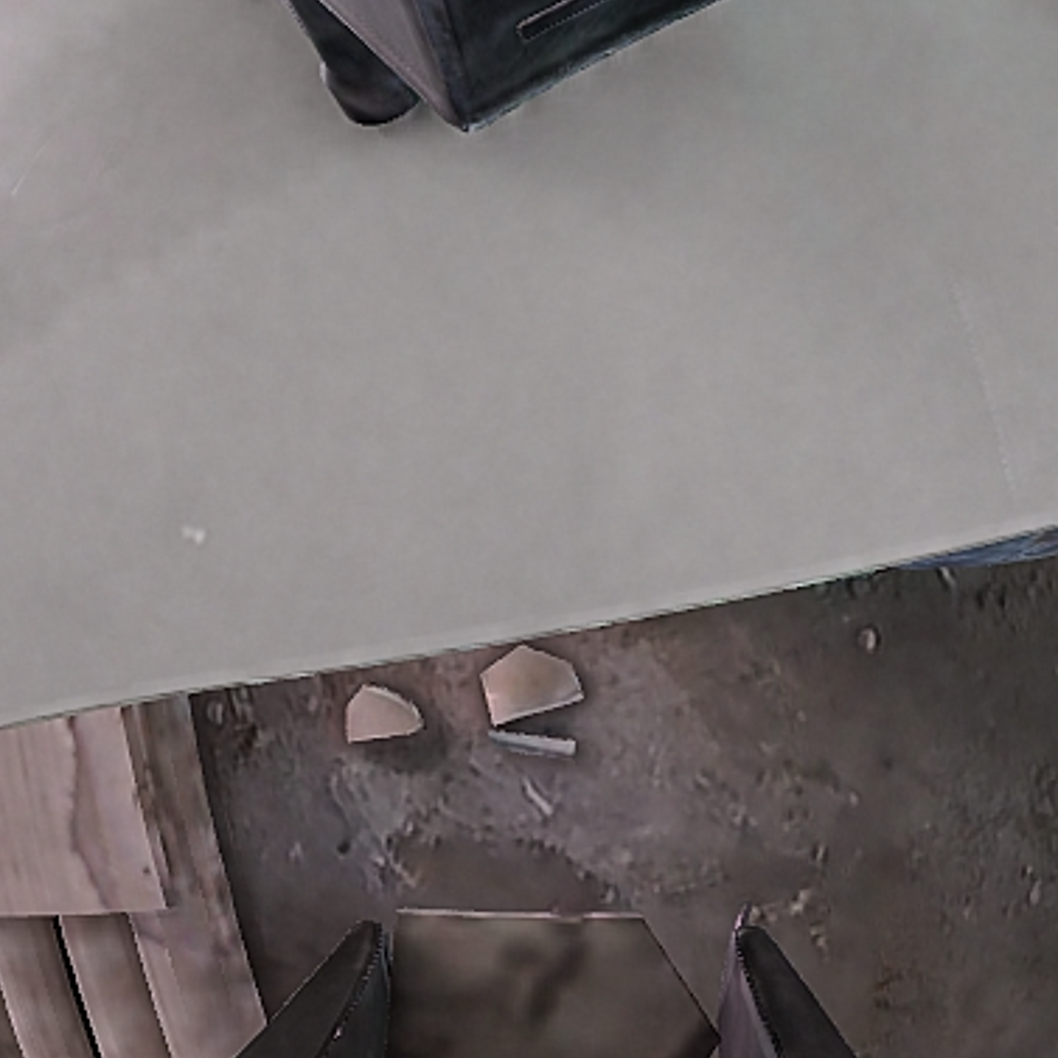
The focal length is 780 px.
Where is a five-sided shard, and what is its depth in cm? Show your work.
Pixel: (509, 686)
Endpoints: (486, 692), (572, 667)
Size in pixels = √((572 − 486)² + (692 − 667)²) = 90 px
Real size ≈ 5.6 cm
Depth = focal length × real size ÷ size in pixels = 780 × 5.6 ÷ 90 = 48.5 cm
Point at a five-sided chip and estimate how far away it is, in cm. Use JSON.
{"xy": [573, 1036], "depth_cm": 8.5}
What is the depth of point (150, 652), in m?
0.118
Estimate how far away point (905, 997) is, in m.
0.412
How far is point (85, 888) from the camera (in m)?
0.409
